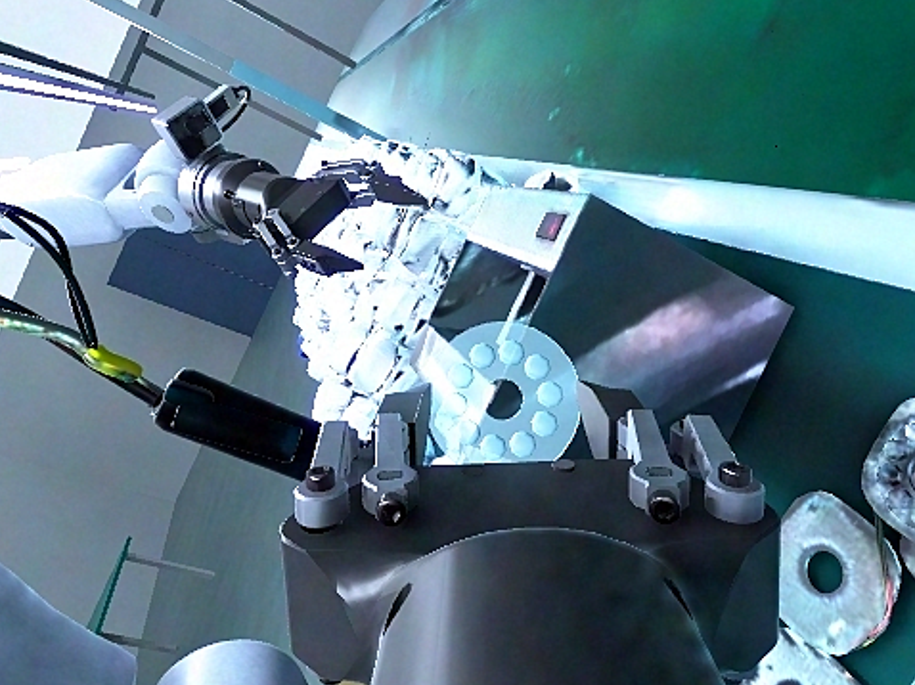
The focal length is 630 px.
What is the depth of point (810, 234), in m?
0.353
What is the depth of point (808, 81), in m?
0.408
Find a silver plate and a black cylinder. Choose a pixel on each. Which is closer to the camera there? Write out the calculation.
Silver plate: pixel (818, 620), depth ≈ 26.5 cm
Black cylinder: pixel (207, 402), depth ≈ 35.0 cm
Comparison: 26.5 < 35.0
Closer to the camera: silver plate
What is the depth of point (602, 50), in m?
0.710
